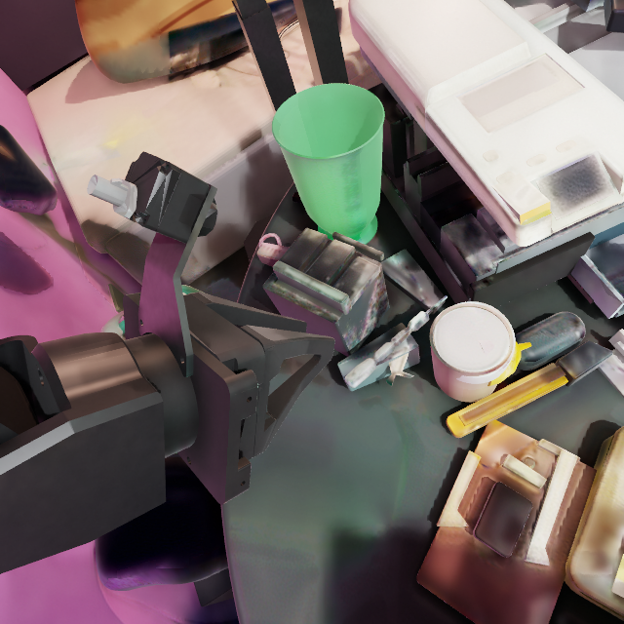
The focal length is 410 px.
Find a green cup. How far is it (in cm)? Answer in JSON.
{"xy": [321, 120], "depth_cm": 34.4}
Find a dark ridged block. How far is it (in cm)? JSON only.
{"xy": [317, 277], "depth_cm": 31.1}
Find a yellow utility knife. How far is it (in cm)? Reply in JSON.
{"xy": [593, 352], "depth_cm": 29.4}
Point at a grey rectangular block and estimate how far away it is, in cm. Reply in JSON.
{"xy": [410, 353], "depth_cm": 31.4}
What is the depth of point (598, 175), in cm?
22.1
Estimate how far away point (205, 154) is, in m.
1.220
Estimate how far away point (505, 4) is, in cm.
28.3
